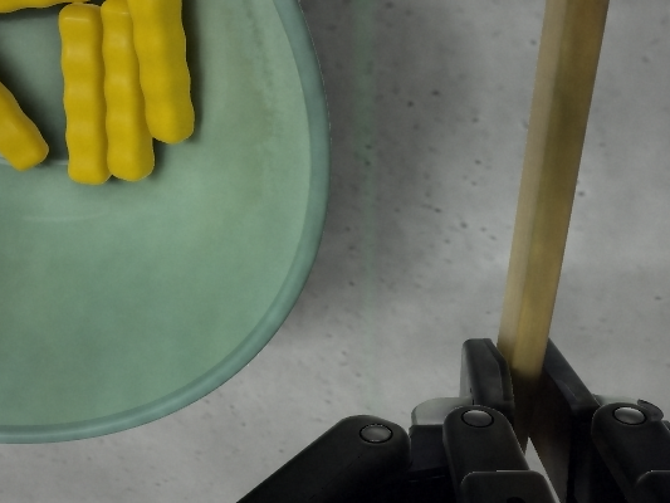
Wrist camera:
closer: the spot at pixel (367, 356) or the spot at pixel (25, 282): The spot at pixel (25, 282).
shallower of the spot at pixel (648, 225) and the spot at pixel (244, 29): The spot at pixel (244, 29).
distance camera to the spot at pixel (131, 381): 19 cm.
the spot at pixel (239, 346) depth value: 17 cm.
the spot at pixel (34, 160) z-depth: 21 cm.
